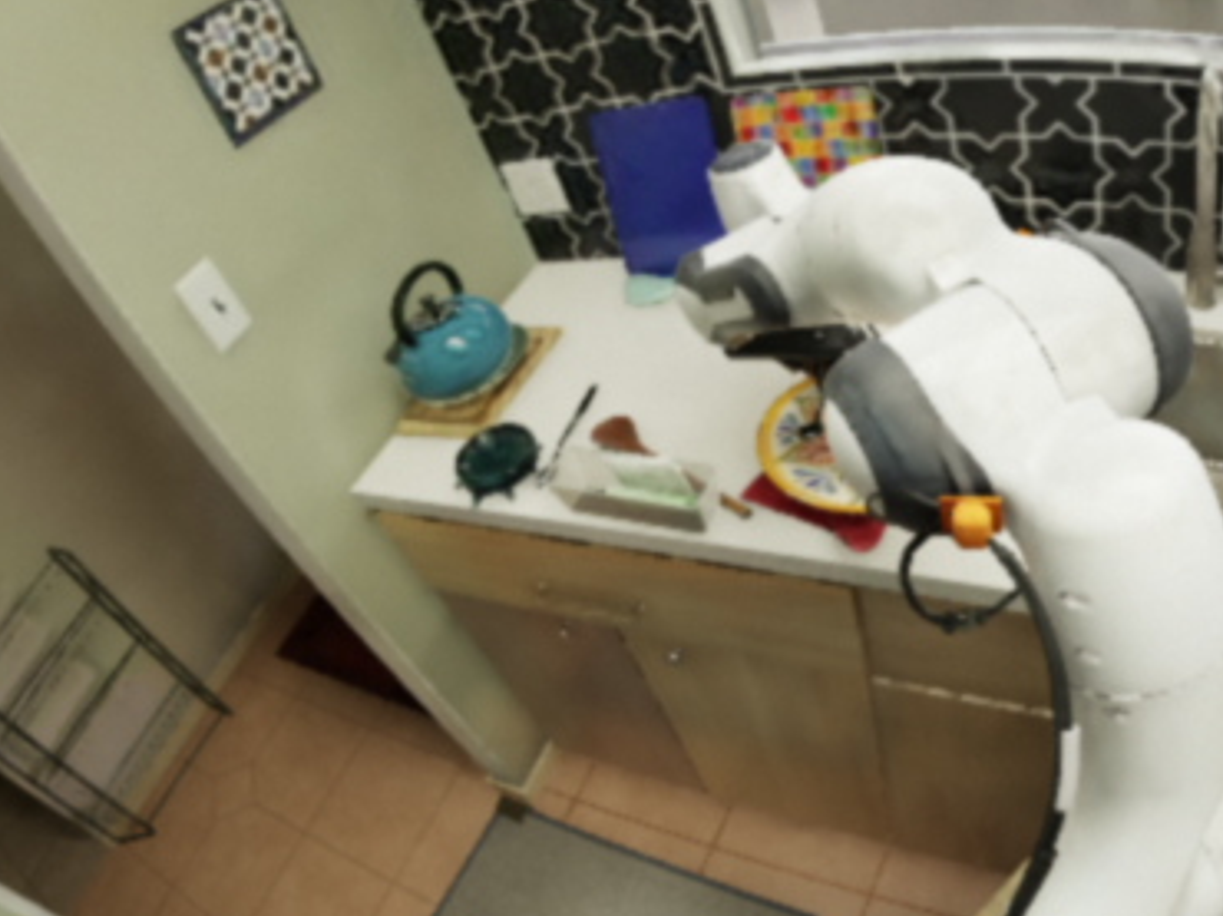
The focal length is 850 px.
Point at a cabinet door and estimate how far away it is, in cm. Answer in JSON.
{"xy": [801, 772], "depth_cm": 142.7}
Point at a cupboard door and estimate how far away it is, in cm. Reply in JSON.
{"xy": [596, 715], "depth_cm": 165.8}
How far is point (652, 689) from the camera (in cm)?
143.1
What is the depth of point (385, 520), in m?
1.376
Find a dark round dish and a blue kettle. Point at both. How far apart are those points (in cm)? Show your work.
Dark round dish: pixel (500, 454), depth ≈ 122.6 cm
Blue kettle: pixel (464, 368), depth ≈ 128.1 cm
Offset in the image plane ≈ 15.8 cm
Depth offset = 128.1 - 122.6 = 5.5 cm
Total distance = sqrt(offset in the image plane^2 + depth offset^2) = sqrt(15.8^2 + 5.5^2) = 16.7 cm
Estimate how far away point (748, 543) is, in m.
0.978
